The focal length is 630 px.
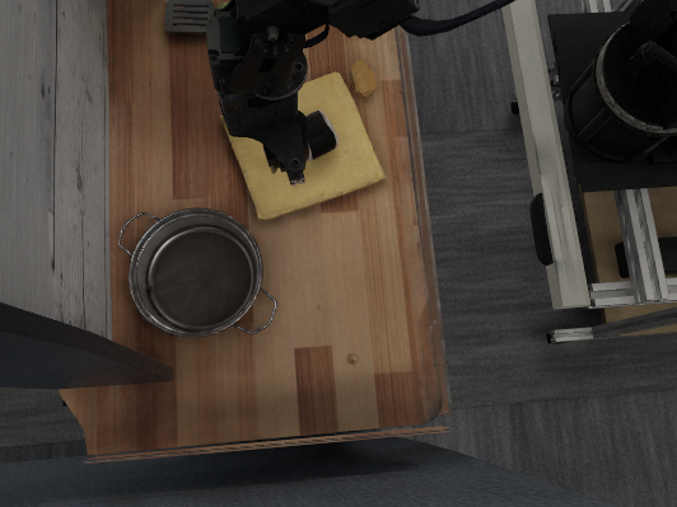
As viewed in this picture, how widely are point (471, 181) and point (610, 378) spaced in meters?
0.43

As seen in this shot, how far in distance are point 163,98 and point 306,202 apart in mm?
154

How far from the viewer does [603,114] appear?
48.6 cm

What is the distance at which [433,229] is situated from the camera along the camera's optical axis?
1150 mm

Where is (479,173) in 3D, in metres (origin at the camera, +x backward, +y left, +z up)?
(-1.180, -0.264, 0.151)

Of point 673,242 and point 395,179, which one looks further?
point 673,242

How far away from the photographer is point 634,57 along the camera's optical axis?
1.471 feet

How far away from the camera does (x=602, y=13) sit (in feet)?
1.88

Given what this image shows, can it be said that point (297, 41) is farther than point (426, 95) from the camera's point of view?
No

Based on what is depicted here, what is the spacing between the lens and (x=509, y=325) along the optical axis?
44.03 inches

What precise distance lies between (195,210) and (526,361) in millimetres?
795

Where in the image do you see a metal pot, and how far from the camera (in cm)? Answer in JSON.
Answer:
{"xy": [204, 278], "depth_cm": 50.0}

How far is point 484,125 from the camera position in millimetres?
1203

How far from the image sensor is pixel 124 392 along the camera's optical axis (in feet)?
1.57

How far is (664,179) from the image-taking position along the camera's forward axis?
0.54 meters

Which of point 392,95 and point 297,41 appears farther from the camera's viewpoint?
point 392,95

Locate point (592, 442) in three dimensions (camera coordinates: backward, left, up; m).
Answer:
(-1.082, -0.435, -0.325)

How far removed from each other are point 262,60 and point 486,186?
0.90 metres
